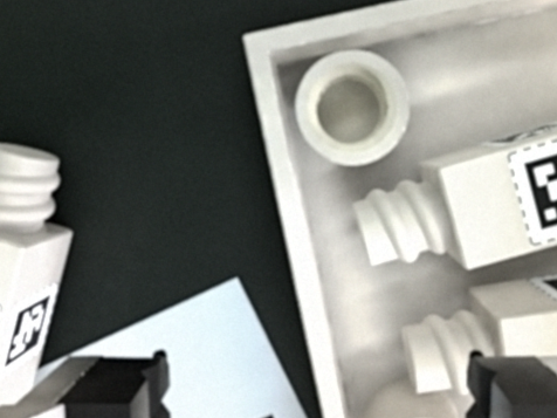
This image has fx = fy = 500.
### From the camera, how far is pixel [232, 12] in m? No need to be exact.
0.17

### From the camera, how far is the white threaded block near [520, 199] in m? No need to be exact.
0.13

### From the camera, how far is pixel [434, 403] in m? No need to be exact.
0.16

